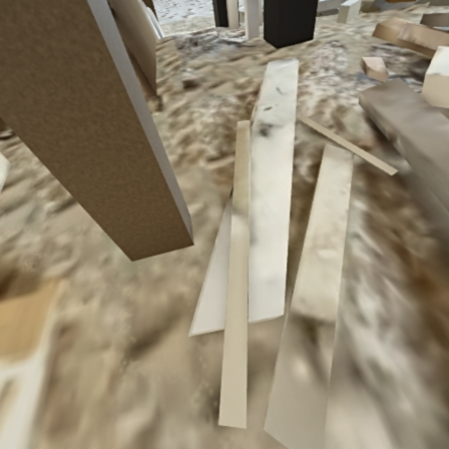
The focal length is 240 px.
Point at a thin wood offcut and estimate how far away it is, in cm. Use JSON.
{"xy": [242, 180], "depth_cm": 31.0}
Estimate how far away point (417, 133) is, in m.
0.313
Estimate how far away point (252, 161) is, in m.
0.352
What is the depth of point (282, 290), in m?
0.223
